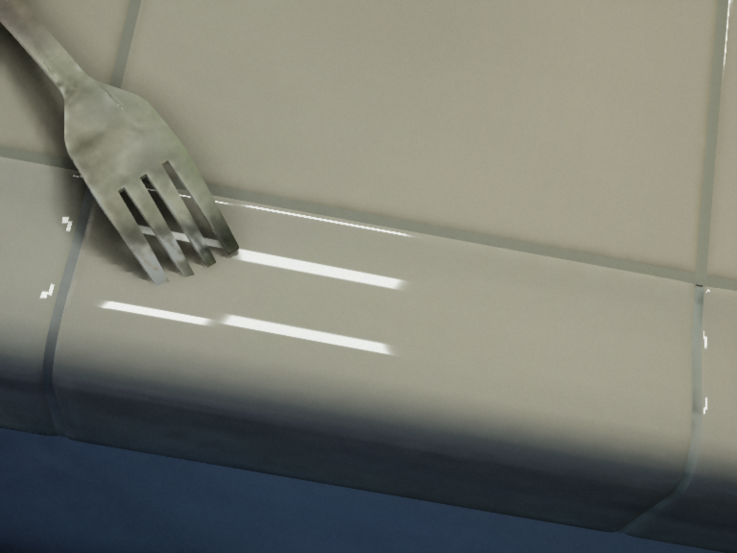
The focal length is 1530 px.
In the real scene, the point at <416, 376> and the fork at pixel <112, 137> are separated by 9cm, point to point.
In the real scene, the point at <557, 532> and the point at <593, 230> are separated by 13cm, point to point.
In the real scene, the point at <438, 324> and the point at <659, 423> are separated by 6cm, point to point.
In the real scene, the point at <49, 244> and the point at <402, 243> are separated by 9cm, point to point.
